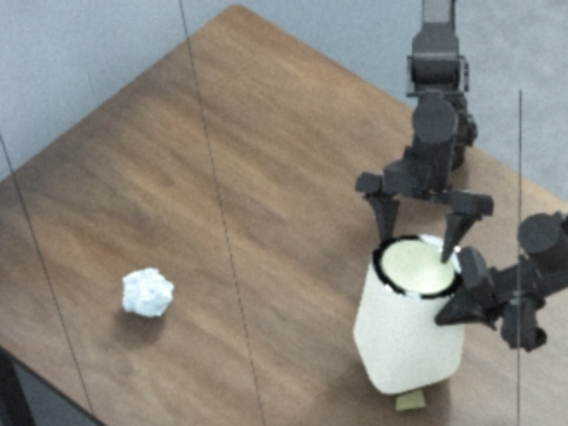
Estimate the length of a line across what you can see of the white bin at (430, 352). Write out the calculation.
Physical size ≈ 21.6 cm
Opposite edges: (405, 235), (411, 389)
Apparent size = √((411 − 405)² + (389 − 235)²) = 154 px
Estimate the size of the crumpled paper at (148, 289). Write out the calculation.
Physical size ≈ 6.6 cm
Opposite edges: (148, 268), (148, 314)
Apparent size = 314 − 268 = 46 px
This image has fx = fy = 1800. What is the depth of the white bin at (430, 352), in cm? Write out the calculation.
Distance = focal length × physical size ÷ apparent size = 1800 × 21.6 ÷ 154 = 252.5 cm
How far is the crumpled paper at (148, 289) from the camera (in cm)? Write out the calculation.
Distance = focal length × physical size ÷ apparent size = 1800 × 6.6 ÷ 46 = 258.3 cm
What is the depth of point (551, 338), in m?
2.60
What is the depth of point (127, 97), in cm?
287.2
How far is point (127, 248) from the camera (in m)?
2.70
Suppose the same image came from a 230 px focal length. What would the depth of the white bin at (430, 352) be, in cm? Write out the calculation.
Distance = focal length × physical size ÷ apparent size = 230 × 21.6 ÷ 154 = 32.3 cm
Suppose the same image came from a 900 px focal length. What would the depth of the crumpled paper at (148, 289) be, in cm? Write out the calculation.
Distance = focal length × physical size ÷ apparent size = 900 × 6.6 ÷ 46 = 129.1 cm
